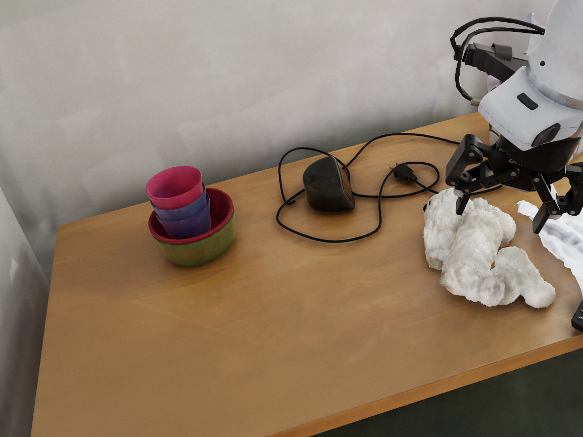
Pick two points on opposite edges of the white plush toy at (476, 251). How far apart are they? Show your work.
Real size: about 15.9 cm
Endpoints: (441, 191), (507, 304)
Size in the image = sqrt((507 - 441)^2 + (304 - 191)^2) = 131 px
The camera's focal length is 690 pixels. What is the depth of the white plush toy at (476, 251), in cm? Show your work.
Depth = focal length * real size / size in the image = 690 * 15.9 / 131 = 83.7 cm
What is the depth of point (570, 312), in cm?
76.8
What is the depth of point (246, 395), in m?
0.743
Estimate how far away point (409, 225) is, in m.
0.936
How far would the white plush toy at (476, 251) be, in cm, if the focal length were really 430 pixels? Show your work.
Depth = focal length * real size / size in the image = 430 * 15.9 / 131 = 52.2 cm
